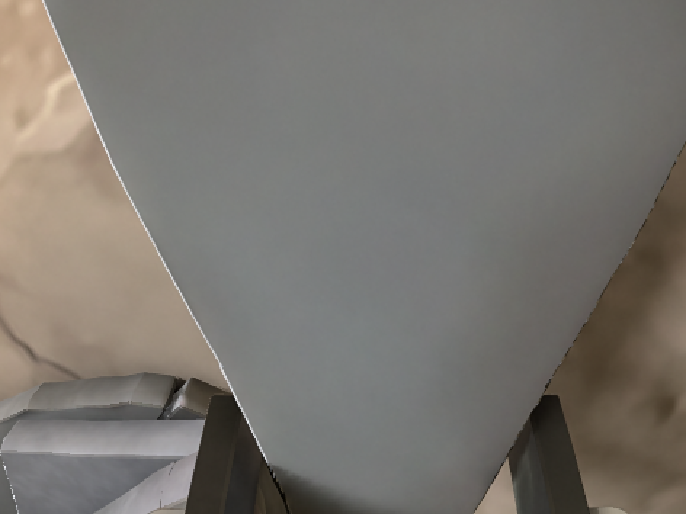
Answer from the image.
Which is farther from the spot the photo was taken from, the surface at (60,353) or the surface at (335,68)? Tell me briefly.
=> The surface at (60,353) sits farther back.
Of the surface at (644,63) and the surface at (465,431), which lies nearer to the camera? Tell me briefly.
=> Pretty sure it's the surface at (644,63).
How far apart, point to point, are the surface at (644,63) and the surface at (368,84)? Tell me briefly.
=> They're about 3.7 cm apart.
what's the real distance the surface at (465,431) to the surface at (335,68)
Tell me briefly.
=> They're about 6.9 cm apart.
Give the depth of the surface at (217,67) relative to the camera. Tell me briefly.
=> That's 6.8 cm.
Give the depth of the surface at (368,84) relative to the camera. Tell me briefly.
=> Maybe 6.8 cm.
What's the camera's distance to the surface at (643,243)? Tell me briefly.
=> Estimated at 17.4 cm.
